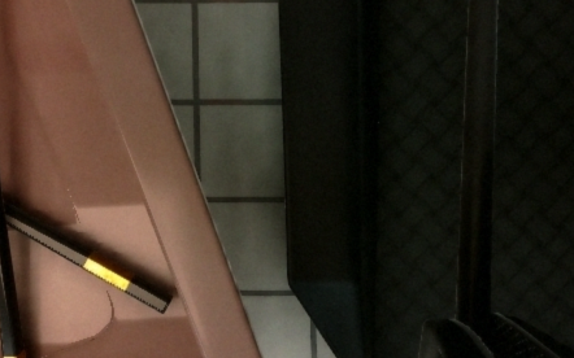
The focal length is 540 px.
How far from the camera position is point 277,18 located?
0.21 metres

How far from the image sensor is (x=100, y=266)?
0.693ft

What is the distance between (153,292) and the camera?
0.700 feet

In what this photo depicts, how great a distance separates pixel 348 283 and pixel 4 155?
0.477ft

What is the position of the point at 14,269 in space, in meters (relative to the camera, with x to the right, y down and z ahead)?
(-0.113, 0.037, 0.219)

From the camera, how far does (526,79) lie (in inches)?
8.33

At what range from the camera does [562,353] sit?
0.310 ft

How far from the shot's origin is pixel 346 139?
0.18 metres

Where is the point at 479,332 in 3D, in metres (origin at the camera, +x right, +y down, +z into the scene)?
(0.039, 0.031, 0.110)

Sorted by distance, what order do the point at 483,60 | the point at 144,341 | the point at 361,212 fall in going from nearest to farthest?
the point at 483,60
the point at 361,212
the point at 144,341

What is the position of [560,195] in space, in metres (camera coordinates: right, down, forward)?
(0.110, 0.007, 0.218)

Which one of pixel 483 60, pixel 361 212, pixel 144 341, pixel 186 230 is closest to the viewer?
pixel 483 60

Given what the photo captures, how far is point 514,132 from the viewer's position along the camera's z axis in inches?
8.44

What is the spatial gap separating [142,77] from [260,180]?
0.10m

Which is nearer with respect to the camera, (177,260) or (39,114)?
(177,260)

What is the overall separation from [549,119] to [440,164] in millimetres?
46

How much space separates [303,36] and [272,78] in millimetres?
36

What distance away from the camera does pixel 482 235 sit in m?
0.11

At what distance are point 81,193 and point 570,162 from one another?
197mm

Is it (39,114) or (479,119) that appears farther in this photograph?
(39,114)

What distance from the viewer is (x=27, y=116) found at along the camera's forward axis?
0.691ft
